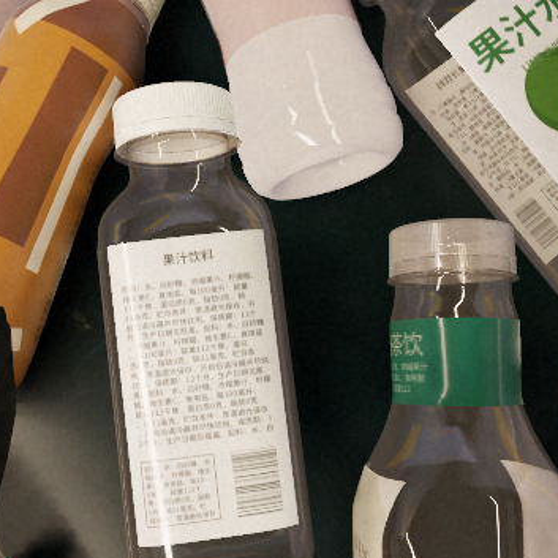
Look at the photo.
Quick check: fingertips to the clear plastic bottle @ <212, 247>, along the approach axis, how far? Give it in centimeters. about 10 cm
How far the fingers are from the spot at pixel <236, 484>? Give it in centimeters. about 11 cm
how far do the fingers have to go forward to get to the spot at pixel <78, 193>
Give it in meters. about 0.13 m
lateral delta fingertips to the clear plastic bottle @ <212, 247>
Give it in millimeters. left by 20 mm
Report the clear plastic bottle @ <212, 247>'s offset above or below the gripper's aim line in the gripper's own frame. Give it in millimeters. down by 29 mm
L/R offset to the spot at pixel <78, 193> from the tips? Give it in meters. left by 0.07 m
